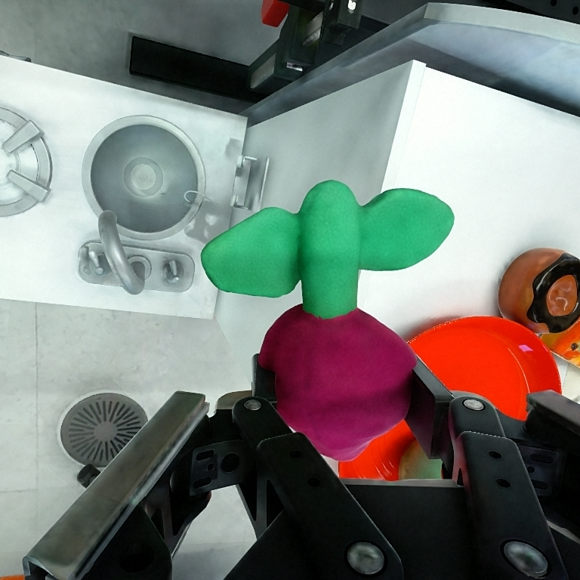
the brown round donut toy seen at (559, 299) approach depth from the jaw tips: 124 millimeters.
L/R of the brown round donut toy seen at (559, 299) w.r.t. gripper: Right.
